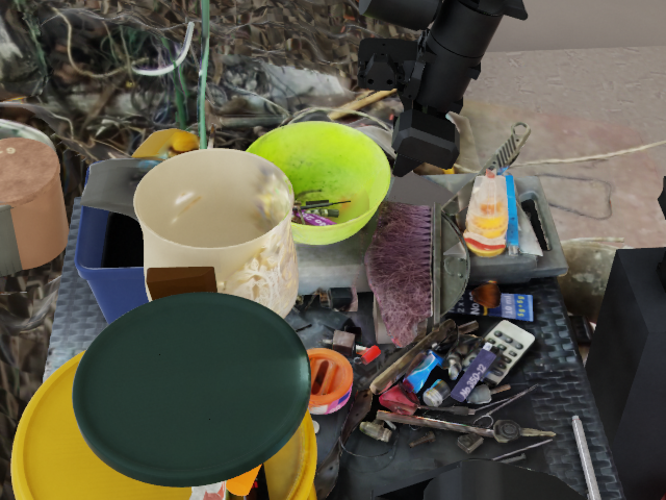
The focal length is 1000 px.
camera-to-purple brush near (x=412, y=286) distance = 110.9 centimetres
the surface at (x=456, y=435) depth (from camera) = 104.0 centimetres
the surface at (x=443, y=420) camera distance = 105.4 centimetres
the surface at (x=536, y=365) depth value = 110.3 centimetres
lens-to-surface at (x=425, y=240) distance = 114.7 centimetres
